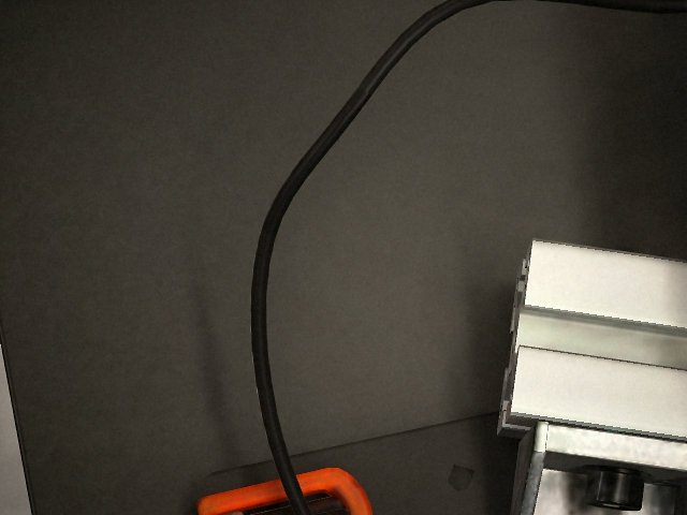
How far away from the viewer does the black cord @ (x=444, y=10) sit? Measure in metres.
Around 0.516 metres.
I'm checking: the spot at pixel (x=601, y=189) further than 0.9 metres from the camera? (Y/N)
N.
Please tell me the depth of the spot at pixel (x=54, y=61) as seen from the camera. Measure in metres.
Around 0.607 metres.
